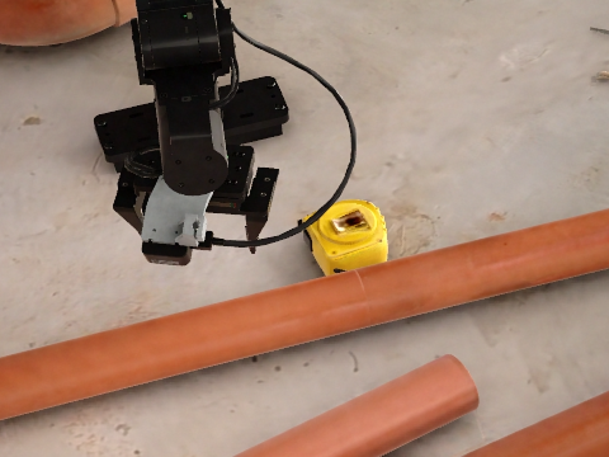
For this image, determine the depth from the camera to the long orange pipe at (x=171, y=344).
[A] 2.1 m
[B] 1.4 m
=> A
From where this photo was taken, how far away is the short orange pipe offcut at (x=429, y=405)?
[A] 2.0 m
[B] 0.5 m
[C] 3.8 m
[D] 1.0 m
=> A
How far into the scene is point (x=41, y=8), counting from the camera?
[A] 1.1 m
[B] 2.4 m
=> B
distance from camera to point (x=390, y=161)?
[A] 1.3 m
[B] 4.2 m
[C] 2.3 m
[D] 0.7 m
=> C
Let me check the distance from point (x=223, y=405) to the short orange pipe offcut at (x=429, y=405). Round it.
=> 0.2 m.
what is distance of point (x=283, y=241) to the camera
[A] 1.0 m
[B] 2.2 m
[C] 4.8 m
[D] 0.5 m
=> B
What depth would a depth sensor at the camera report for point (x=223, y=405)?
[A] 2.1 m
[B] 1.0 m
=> A
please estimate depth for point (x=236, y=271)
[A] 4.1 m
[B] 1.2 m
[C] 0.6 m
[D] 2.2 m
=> D
